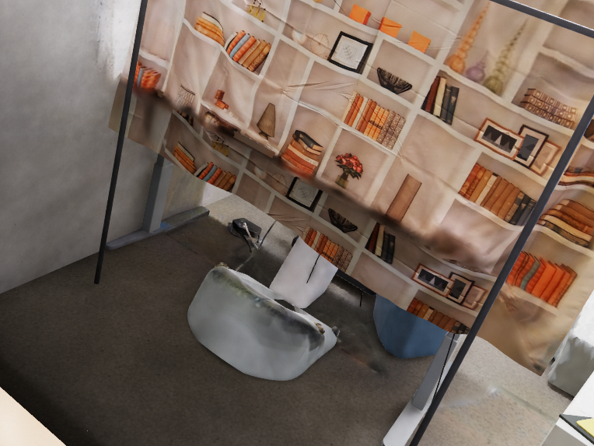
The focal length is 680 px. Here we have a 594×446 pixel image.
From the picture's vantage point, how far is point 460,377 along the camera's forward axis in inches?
117.04

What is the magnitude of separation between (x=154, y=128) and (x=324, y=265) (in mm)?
1010

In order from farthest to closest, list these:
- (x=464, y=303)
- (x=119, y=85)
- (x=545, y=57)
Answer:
(x=119, y=85) > (x=464, y=303) > (x=545, y=57)

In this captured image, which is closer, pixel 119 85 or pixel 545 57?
pixel 545 57

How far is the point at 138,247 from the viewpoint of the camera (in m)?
3.099

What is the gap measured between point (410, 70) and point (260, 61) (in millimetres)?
517

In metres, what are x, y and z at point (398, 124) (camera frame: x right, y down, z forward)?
(0.300, -0.293, 2.023)

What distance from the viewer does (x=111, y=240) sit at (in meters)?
3.025

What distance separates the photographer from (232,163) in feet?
7.875

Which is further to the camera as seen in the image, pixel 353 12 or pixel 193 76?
pixel 193 76

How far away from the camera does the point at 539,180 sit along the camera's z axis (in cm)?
186.4

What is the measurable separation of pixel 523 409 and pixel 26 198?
2.177m

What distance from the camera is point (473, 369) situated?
305.1 cm

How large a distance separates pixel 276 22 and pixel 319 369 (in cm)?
138.0

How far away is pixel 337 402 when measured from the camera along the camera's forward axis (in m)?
2.626

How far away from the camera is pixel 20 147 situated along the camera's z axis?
231.3 centimetres

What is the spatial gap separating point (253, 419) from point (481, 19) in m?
1.525

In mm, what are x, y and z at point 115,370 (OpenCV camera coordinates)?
(-654, 530, 2432)

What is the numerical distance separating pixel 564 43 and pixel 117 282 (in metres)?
1.942

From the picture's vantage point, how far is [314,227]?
229.0 centimetres

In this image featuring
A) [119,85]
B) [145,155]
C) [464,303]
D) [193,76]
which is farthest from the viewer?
[145,155]

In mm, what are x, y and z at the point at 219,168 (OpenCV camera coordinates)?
(-279, -196, 2428)

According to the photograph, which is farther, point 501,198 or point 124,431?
point 124,431
